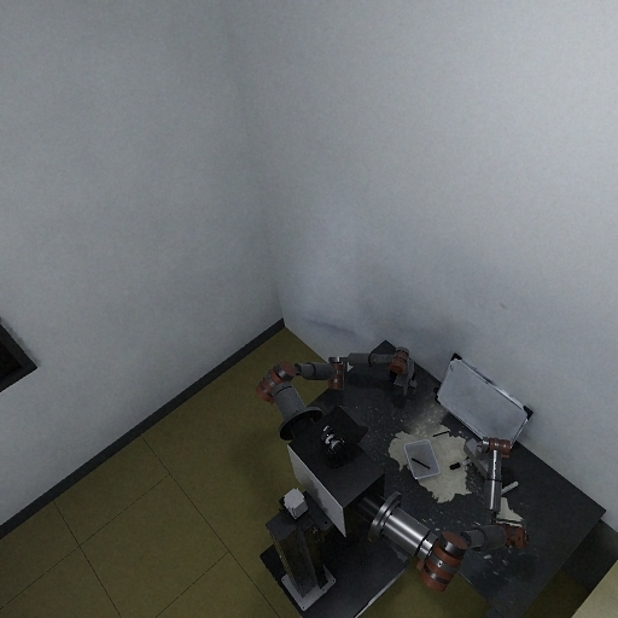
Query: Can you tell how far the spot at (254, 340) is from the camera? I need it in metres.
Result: ~3.72 m
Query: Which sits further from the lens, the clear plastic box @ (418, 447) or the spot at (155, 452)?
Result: the spot at (155, 452)
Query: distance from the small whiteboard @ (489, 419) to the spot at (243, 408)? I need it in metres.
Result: ~1.66 m
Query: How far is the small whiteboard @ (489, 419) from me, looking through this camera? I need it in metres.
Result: ~2.35 m
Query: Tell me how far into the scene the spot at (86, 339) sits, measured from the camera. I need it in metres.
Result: ~2.73 m
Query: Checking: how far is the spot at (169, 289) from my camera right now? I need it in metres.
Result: ~2.93 m
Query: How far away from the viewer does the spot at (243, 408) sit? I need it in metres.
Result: ~3.50 m
